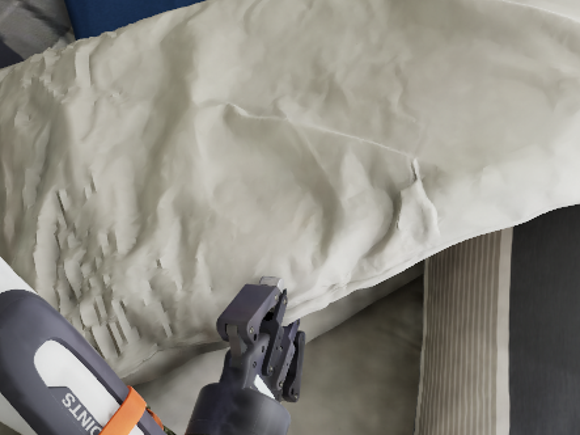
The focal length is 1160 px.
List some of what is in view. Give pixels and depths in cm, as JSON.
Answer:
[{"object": "white pillow", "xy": [155, 139], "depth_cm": 105.4}]

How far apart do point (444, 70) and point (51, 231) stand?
1.198ft

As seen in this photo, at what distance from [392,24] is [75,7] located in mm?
492

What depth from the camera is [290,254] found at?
0.933 meters

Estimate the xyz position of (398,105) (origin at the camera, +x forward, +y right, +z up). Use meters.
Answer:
(0.982, 0.090, 0.093)

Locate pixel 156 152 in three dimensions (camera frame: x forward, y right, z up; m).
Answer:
(1.030, -0.119, 0.058)

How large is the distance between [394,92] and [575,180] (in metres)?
0.179

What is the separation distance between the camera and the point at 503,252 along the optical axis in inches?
38.72

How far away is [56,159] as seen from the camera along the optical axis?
1.043 m

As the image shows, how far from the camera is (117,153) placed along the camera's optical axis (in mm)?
1040

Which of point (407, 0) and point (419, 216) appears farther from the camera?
point (407, 0)

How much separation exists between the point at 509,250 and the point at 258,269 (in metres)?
0.211

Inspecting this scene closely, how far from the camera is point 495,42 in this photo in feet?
3.261

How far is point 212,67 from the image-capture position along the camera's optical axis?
1103 mm

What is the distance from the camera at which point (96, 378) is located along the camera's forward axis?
0.673 meters

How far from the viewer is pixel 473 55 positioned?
3.248 feet
